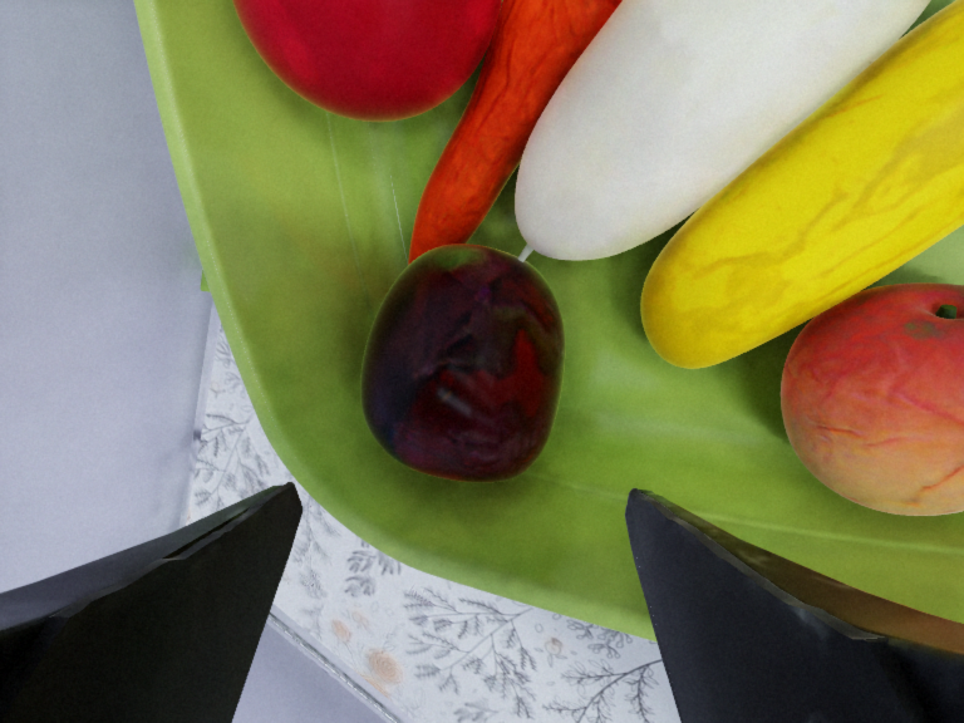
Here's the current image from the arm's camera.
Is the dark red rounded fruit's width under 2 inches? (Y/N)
N
